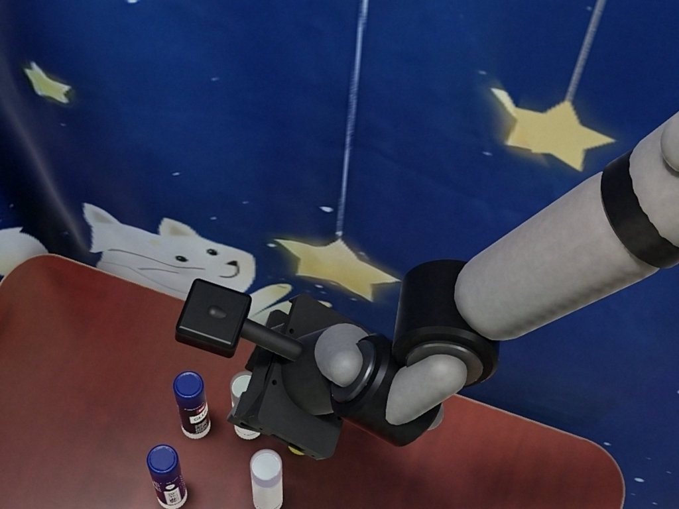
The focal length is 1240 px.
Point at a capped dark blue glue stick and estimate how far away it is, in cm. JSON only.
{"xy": [169, 496], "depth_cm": 102.5}
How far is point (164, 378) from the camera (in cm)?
111.3
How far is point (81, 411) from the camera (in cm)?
109.5
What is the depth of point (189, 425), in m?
1.059
